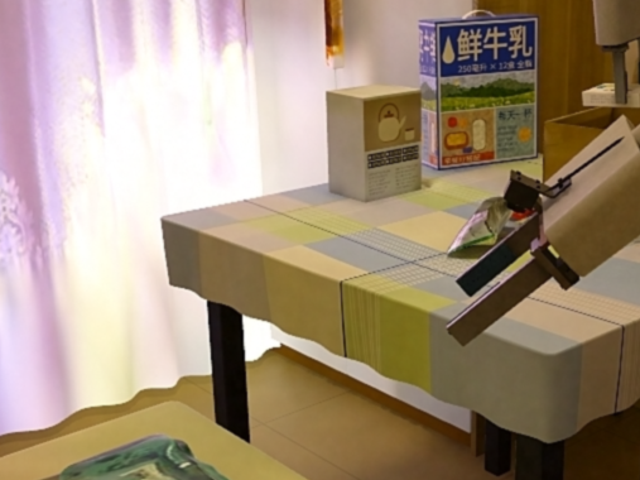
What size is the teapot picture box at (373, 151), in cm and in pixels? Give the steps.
Real size ≈ 21.2 cm
Edges: (373, 84), (373, 200)
Size in the image = 200 - 84 = 116 px
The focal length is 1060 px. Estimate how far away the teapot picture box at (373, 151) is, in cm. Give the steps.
Distance from the camera = focal length * real size / size in the image = 1060 * 21.2 / 116 = 193.7 cm
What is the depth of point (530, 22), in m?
2.058
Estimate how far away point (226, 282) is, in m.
1.654
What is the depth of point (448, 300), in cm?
135.5
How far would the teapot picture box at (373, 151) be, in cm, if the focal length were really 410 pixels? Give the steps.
Distance from the camera = focal length * real size / size in the image = 410 * 21.2 / 116 = 74.9 cm
